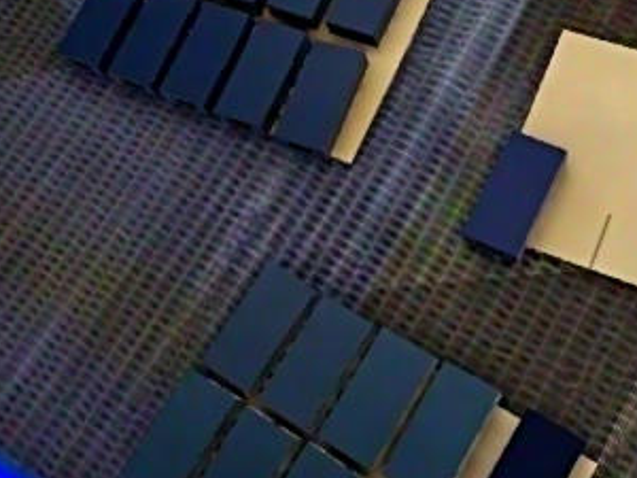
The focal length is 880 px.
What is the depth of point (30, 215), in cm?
127.2
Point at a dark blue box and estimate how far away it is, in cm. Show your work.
Location: (300, 396)
Endpoints: (284, 417), (351, 310)
Apparent size = √((351 − 284)² + (417 − 310)²) = 126 px
Real size ≈ 15.3 cm
Distance from the camera = focal length × real size ÷ apparent size = 880 × 15.3 ÷ 126 = 106.9 cm
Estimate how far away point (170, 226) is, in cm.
122.7
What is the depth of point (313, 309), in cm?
114.1
